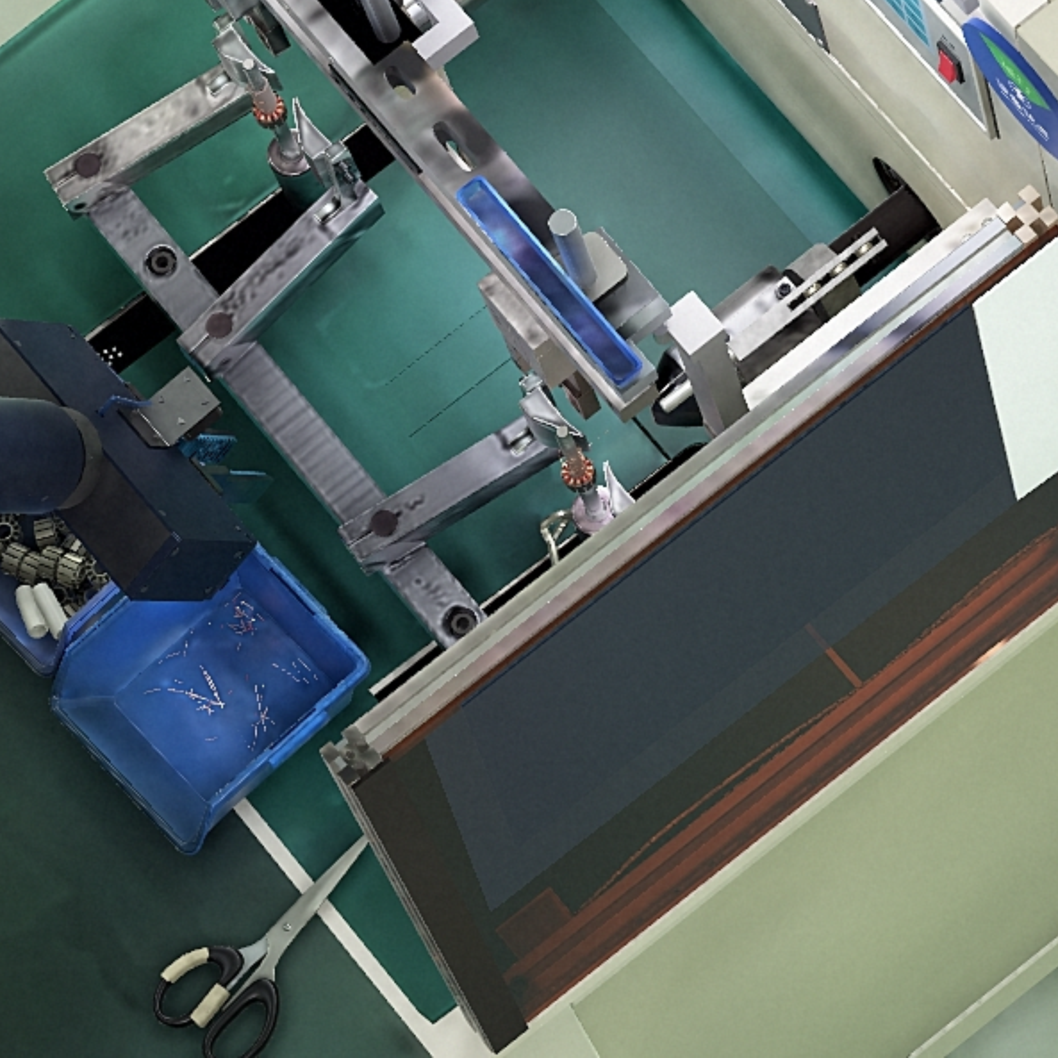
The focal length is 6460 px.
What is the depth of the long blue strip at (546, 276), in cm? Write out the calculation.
Actual span ≈ 12.4 cm
Edge pixels: (466, 183), (633, 378)
Span in the image = √((633 - 466)² + (378 - 183)²) = 257 px
Depth = focal length · actual span / span in the image = 6460 · 12.4 / 257 = 311.7 cm
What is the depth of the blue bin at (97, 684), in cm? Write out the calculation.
Actual span ≈ 14.5 cm
Edge pixels: (107, 773), (306, 588)
Span in the image = √((306 - 107)² + (773 - 588)²) = 272 px
Depth = focal length · actual span / span in the image = 6460 · 14.5 / 272 = 344.4 cm
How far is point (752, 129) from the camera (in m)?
3.493
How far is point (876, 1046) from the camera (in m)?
3.840
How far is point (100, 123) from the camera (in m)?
3.564
